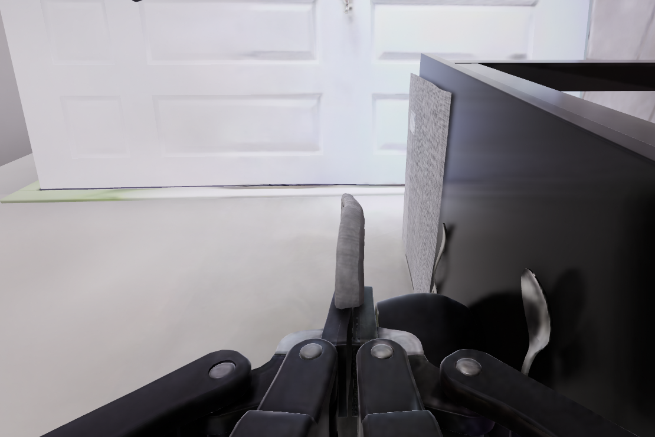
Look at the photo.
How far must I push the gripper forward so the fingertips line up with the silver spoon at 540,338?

I'd say 9.2 centimetres.

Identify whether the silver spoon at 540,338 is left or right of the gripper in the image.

Confirmed: right.

